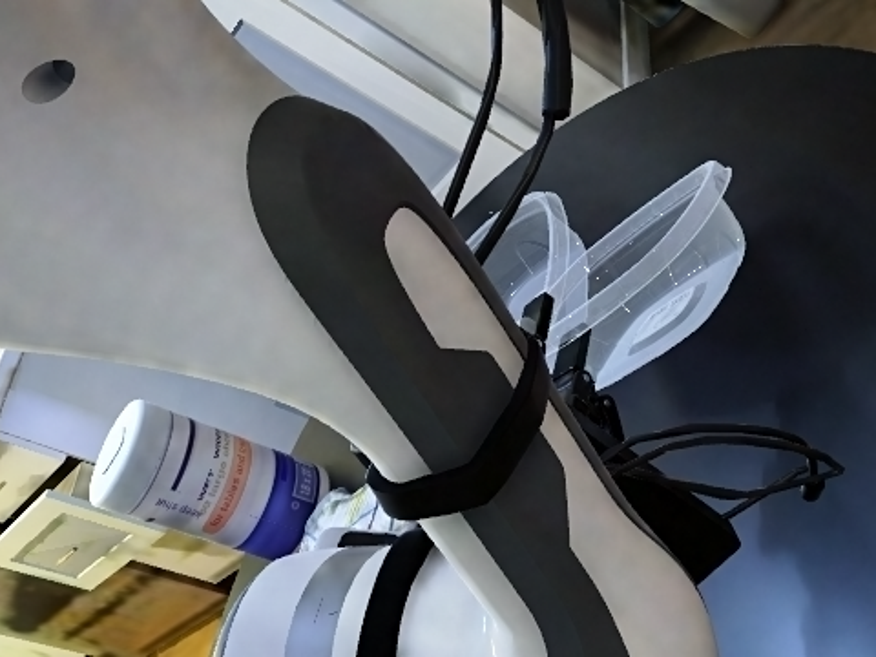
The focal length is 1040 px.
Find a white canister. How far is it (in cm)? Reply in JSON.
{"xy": [210, 460], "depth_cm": 101.0}
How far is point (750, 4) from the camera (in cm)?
216.3
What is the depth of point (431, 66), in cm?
231.7
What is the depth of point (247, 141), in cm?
24.2
